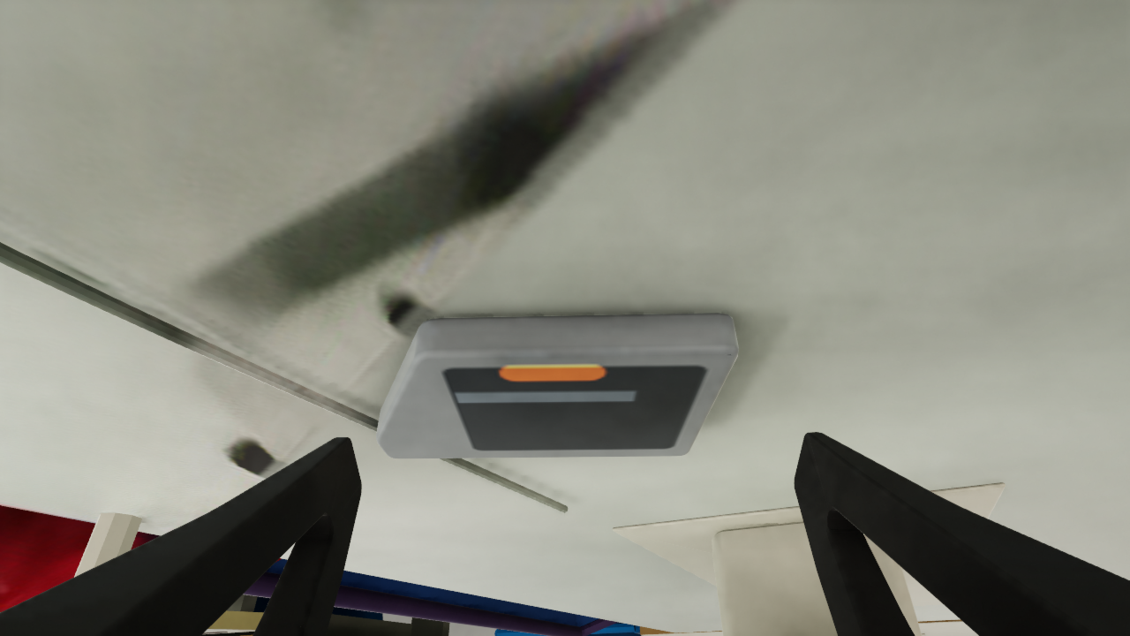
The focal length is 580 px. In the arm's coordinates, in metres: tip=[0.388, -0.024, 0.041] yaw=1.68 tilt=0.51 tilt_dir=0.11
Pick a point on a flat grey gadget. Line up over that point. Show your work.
Flat grey gadget: at (493, 413)
Spot straight below the gripper: (575, 363)
Error right in the image ≈ -0.021 m
Error up in the image ≈ -0.028 m
Image right, in the arm's axes = (cos(yaw), sin(yaw)) = (cos(1.68), sin(1.68)) = (-0.109, 0.994)
Image up, in the arm's axes = (-sin(yaw), cos(yaw)) = (-0.994, -0.109)
Move = error right * image right + error up * image up = -0.021 * (-0.109, 0.994) + (-0.028) * (-0.994, -0.109) = (0.030, -0.018) m
Target = tip + move = (0.388, -0.024) + (0.030, -0.018) = (0.418, -0.042) m
Length of the move = sqrt(0.030^2 + (-0.018)^2) = 0.035 m
Lined up to begin with (within 0.02 m)? 0.035 >= 0.02, so no
